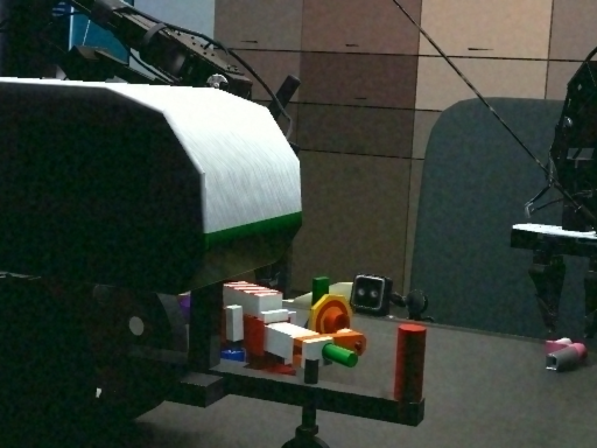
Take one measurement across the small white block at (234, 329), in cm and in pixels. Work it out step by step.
Actual span: about 4.9 cm
Endpoints: (233, 305), (235, 352)
Apparent span = sqrt((235 - 233)^2 + (352 - 305)^2) = 47 px
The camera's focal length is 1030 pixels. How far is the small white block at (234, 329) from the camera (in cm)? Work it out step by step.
Distance from the camera = focal length * actual span / apparent span = 1030 * 4.9 / 47 = 107.4 cm
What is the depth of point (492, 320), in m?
1.90
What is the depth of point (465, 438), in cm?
89.1
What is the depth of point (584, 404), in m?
1.01
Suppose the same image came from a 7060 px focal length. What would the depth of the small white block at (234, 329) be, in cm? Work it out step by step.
Distance from the camera = focal length * actual span / apparent span = 7060 * 4.9 / 47 = 736.0 cm
